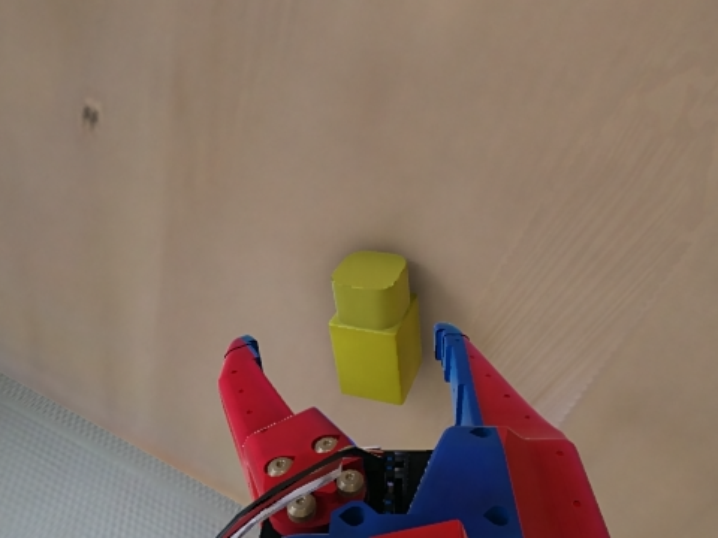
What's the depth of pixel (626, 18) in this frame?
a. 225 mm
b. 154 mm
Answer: b. 154 mm
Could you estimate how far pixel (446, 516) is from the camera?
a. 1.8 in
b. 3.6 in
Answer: b. 3.6 in
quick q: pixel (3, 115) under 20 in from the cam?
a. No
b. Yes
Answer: b. Yes
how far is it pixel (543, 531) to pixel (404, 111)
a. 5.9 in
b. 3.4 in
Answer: a. 5.9 in
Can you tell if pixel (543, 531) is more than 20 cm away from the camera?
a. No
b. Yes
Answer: a. No
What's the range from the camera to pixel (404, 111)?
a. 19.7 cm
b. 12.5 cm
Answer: a. 19.7 cm
